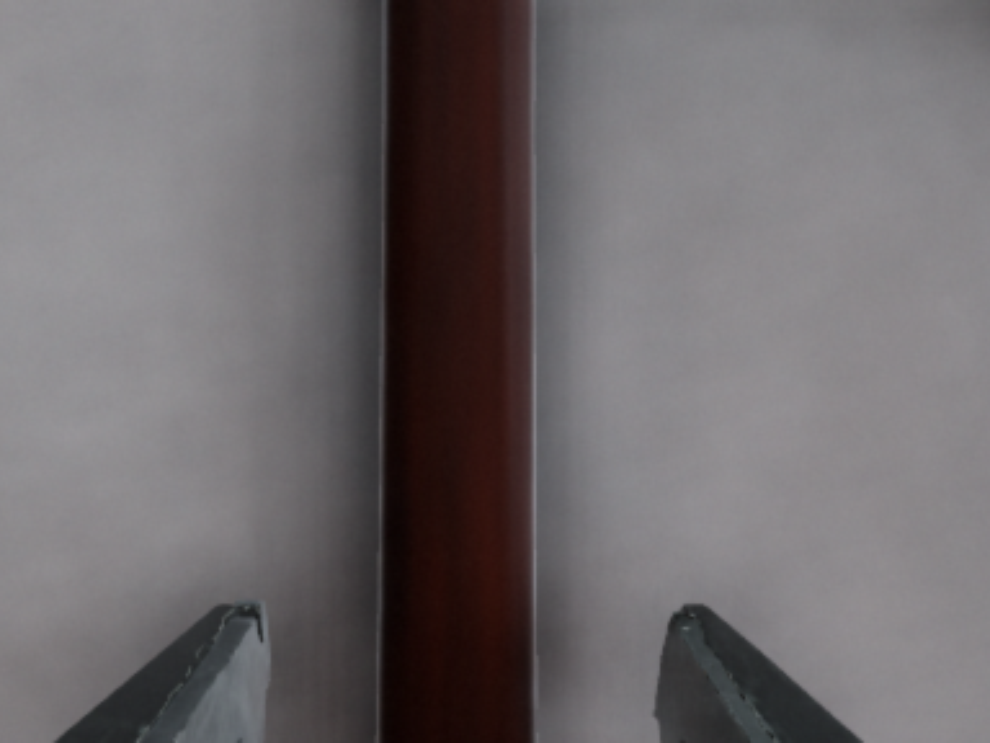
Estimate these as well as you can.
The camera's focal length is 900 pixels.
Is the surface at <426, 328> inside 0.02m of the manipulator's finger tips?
nope

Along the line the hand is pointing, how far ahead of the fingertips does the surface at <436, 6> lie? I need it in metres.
0.014m

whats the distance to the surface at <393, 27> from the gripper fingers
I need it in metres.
0.064m

